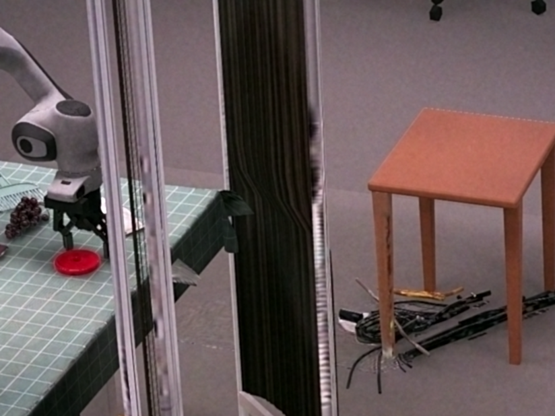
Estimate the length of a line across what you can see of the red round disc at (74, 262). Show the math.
Actual size ≈ 9.6 cm
Edges: (53, 262), (100, 262)
Size in the image = 100 − 53 = 47 px
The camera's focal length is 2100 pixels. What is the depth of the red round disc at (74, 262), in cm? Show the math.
Distance = focal length × actual size / size in the image = 2100 × 9.6 / 47 = 428.9 cm
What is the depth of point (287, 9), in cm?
423.6
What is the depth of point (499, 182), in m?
5.15
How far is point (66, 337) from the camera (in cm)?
410.4
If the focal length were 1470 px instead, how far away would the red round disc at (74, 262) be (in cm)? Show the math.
Distance = focal length × actual size / size in the image = 1470 × 9.6 / 47 = 300.3 cm
